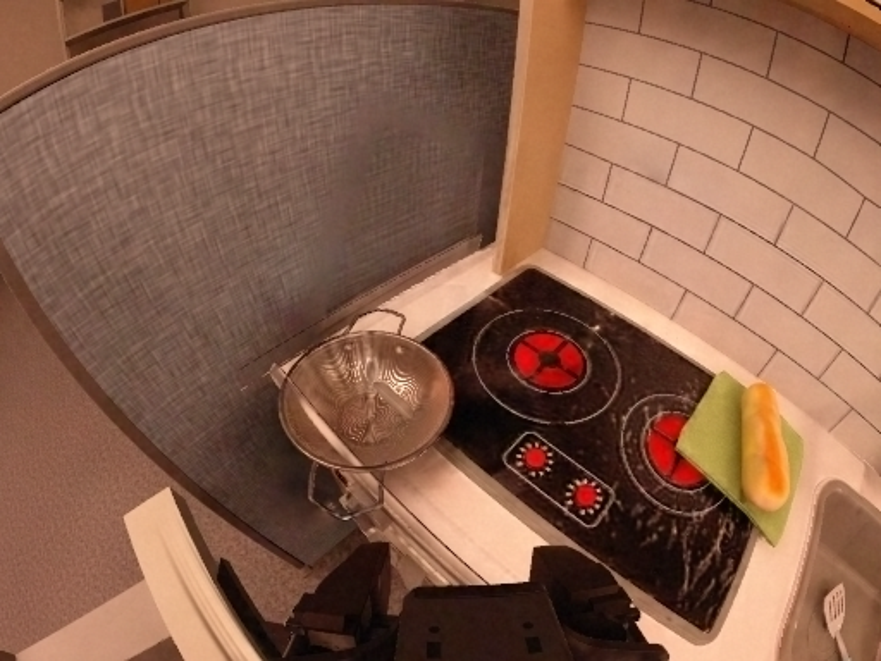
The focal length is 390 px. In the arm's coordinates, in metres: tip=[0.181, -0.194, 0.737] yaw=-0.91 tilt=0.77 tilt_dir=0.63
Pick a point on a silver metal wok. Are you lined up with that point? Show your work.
Silver metal wok: pixel (386, 438)
Spot straight below the gripper: (434, 620)
Offset right in the picture ≈ -0.038 m
Offset up in the picture ≈ 0.084 m
Picture right, in the arm's axes = (cos(yaw), sin(yaw)) = (cos(-0.91), sin(-0.91)) = (0.614, -0.790)
Picture up, in the arm's axes = (-sin(yaw), cos(yaw)) = (0.790, 0.614)
Move = offset right × picture right + offset up × picture up = -0.038 × (0.614, -0.790) + 0.084 × (0.790, 0.614) = (0.043, 0.082) m
Target = tip + move = (0.181, -0.194) + (0.043, 0.082) = (0.224, -0.112) m
Distance to move = √(0.043² + 0.082²) = 0.093 m
Lined up (within 0.02 m)? 0.093 ≥ 0.02, so no
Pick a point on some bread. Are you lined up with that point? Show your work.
Bread: pixel (759, 401)
Spot straight below the gripper: (434, 620)
Offset right in the picture ≈ 0.217 m
Offset up in the picture ≈ 0.080 m
Picture right, in the arm's axes = (cos(yaw), sin(yaw)) = (cos(-0.91), sin(-0.91)) = (0.614, -0.790)
Picture up, in the arm's axes = (-sin(yaw), cos(yaw)) = (0.790, 0.614)
Move = offset right × picture right + offset up × picture up = 0.217 × (0.614, -0.790) + 0.080 × (0.790, 0.614) = (0.196, -0.122) m
Target = tip + move = (0.181, -0.194) + (0.196, -0.122) = (0.377, -0.316) m
Distance to move = √(0.196² + (-0.122)²) = 0.231 m
Lined up (within 0.02 m)? 0.231 ≥ 0.02, so no
